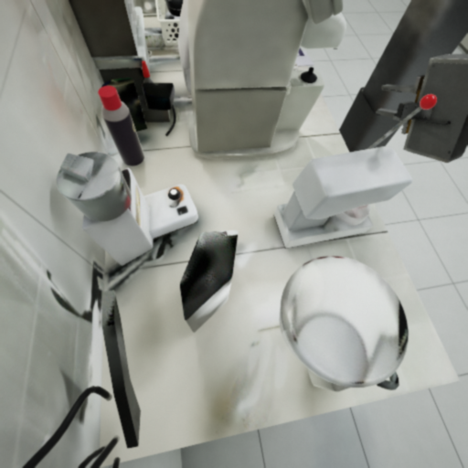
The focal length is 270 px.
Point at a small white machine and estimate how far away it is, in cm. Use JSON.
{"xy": [117, 233], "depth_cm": 43.2}
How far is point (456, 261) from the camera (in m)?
1.571
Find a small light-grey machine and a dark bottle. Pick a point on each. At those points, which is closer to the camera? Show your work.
Small light-grey machine: at (331, 207), depth ≈ 42.5 cm
Dark bottle: at (111, 105), depth ≈ 49.6 cm
Comparison: 42.5 < 49.6
Answer: small light-grey machine
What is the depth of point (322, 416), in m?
1.184
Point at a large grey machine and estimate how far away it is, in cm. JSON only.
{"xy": [234, 37], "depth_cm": 42.0}
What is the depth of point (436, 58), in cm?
41.7
